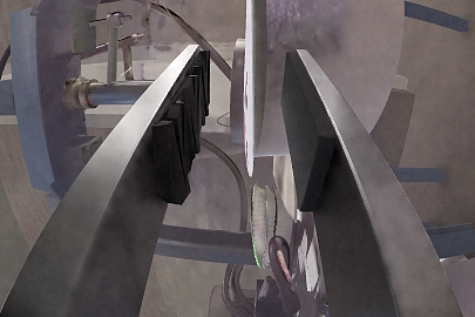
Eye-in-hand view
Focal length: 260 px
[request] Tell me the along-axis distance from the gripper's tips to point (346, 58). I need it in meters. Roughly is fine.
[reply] 0.04 meters more.
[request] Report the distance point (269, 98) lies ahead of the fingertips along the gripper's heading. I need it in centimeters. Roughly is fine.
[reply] About 4 centimeters along the axis.
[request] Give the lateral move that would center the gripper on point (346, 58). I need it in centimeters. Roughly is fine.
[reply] About 5 centimeters right, I think.
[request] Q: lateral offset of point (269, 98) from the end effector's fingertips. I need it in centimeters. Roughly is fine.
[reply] For point (269, 98): 1 centimeter right.
